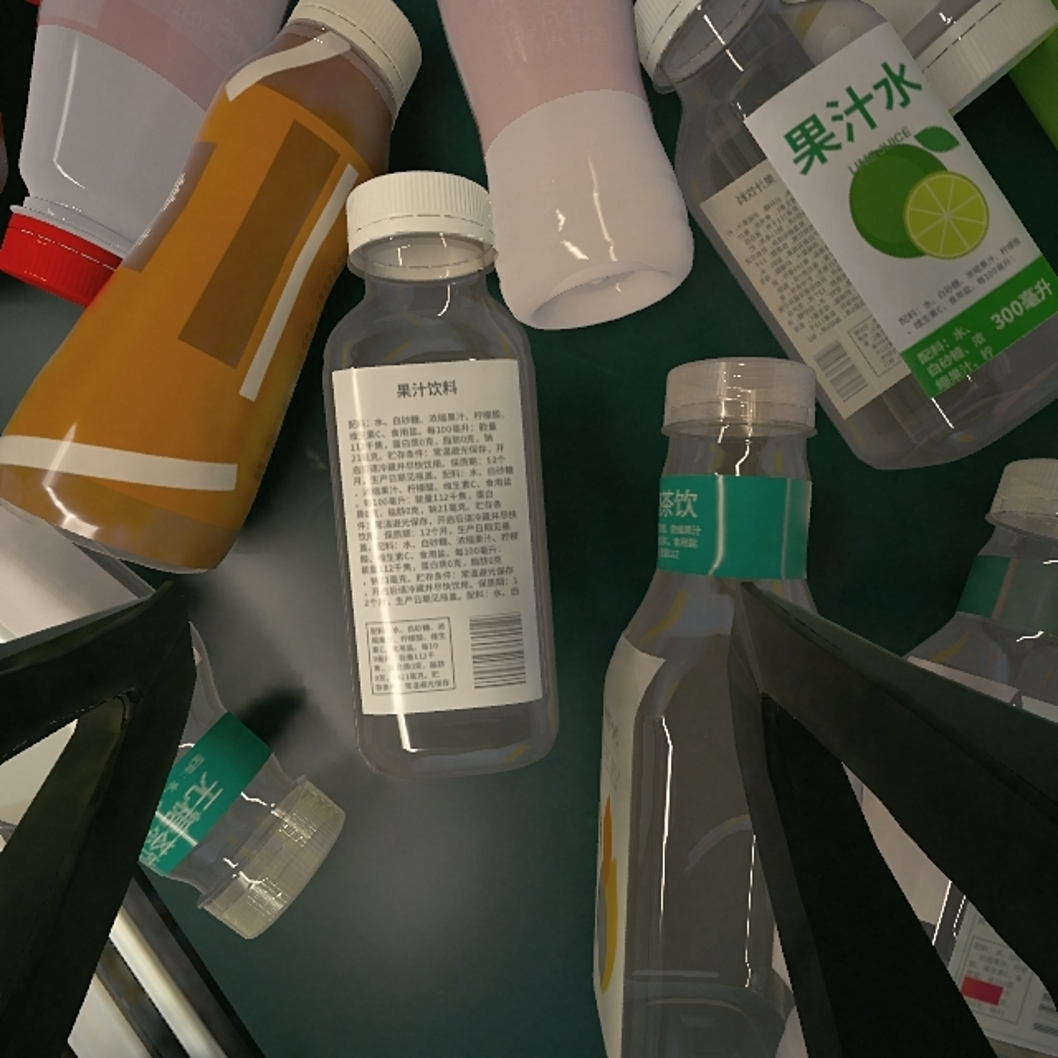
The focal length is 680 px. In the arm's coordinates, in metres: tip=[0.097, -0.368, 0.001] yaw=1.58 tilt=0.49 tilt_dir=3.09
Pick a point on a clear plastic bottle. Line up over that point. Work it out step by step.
Clear plastic bottle: pixel (427, 390)
Going straight down, the gripper lands at: (481, 583)
Gap right in the picture ≈ -0.013 m
Gap up in the picture ≈ 0.046 m
Picture right, in the arm's axes = (cos(yaw), sin(yaw)) = (cos(1.58), sin(1.58)) = (-0.009, 1.000)
Picture up, in the arm's axes = (-sin(yaw), cos(yaw)) = (-1.000, -0.009)
Move = gap right × picture right + gap up × picture up = -0.013 × (-0.009, 1.000) + 0.046 × (-1.000, -0.009) = (-0.046, -0.013) m
Target = tip + move = (0.097, -0.368) + (-0.046, -0.013) = (0.051, -0.381) m
Distance to move = √((-0.046)² + (-0.013)²) = 0.048 m
Lined up to begin with (within 0.02 m)? 0.048 ≥ 0.02, so no
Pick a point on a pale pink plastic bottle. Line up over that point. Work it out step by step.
Pale pink plastic bottle: pixel (557, 116)
Going straight down, the gripper lands at: (481, 583)
Gap right in the picture ≈ 0.019 m
Gap up in the picture ≈ 0.116 m
Picture right, in the arm's axes = (cos(yaw), sin(yaw)) = (cos(1.58), sin(1.58)) = (-0.009, 1.000)
Picture up, in the arm's axes = (-sin(yaw), cos(yaw)) = (-1.000, -0.009)
Move = gap right × picture right + gap up × picture up = 0.019 × (-0.009, 1.000) + 0.116 × (-1.000, -0.009) = (-0.116, 0.018) m
Target = tip + move = (0.097, -0.368) + (-0.116, 0.018) = (-0.019, -0.350) m
Distance to move = √((-0.116)² + 0.018²) = 0.117 m
Lined up to begin with (within 0.02 m)? 0.117 ≥ 0.02, so no
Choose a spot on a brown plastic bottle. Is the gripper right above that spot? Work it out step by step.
Brown plastic bottle: pixel (181, 417)
Going straight down, the gripper lands at: (481, 583)
Gap right in the picture ≈ -0.074 m
Gap up in the picture ≈ 0.041 m
Picture right, in the arm's axes = (cos(yaw), sin(yaw)) = (cos(1.58), sin(1.58)) = (-0.009, 1.000)
Picture up, in the arm's axes = (-sin(yaw), cos(yaw)) = (-1.000, -0.009)
Move = gap right × picture right + gap up × picture up = -0.074 × (-0.009, 1.000) + 0.041 × (-1.000, -0.009) = (-0.040, -0.074) m
Target = tip + move = (0.097, -0.368) + (-0.040, -0.074) = (0.057, -0.442) m
Distance to move = √((-0.040)² + (-0.074)²) = 0.084 m
Lined up (within 0.02 m)? 0.084 ≥ 0.02, so no
